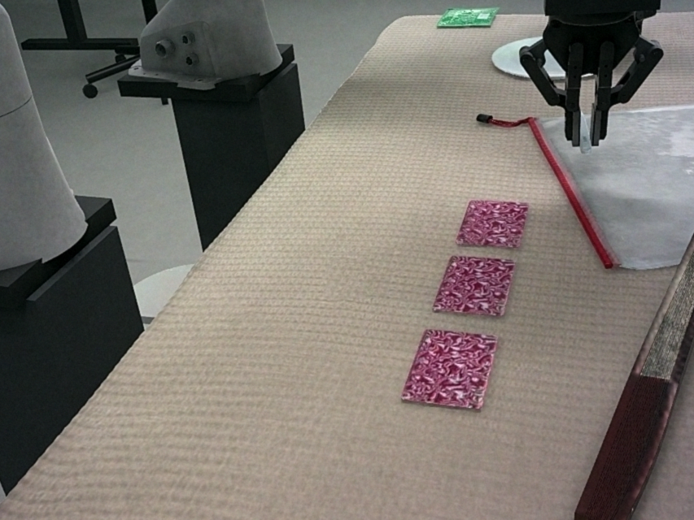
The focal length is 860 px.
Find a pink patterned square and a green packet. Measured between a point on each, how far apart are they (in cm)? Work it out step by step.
Pink patterned square: at (441, 360), depth ≈ 65.2 cm
Green packet: at (486, 15), depth ≈ 138.4 cm
Offset in the image plane ≈ 49.6 cm
Depth offset = 138.4 - 65.2 = 73.2 cm
Total distance = √(offset in the image plane² + depth offset²) = √(49.6² + 73.2²) = 88.4 cm
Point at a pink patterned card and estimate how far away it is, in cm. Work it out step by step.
Pixel: (500, 215)
Opposite edges: (462, 221), (523, 225)
Span in the image = √((523 - 462)² + (225 - 221)²) = 61 px
Physical span ≈ 5.7 cm
Depth = focal length × physical span / span in the image = 860 × 5.7 / 61 = 80.4 cm
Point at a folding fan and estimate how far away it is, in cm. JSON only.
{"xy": [632, 432], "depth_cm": 55.6}
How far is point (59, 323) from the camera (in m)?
0.83
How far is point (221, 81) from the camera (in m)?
1.18
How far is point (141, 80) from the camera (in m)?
1.22
